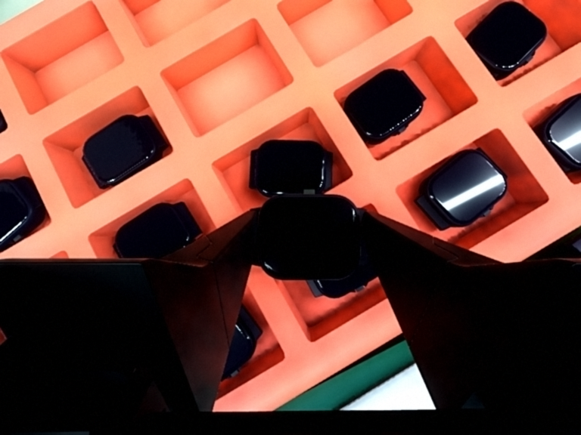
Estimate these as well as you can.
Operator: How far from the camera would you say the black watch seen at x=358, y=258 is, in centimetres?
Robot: 10.9 cm
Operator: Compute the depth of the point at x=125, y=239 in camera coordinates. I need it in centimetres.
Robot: 15.8 cm
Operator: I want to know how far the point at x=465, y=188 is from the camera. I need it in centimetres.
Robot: 15.2 cm
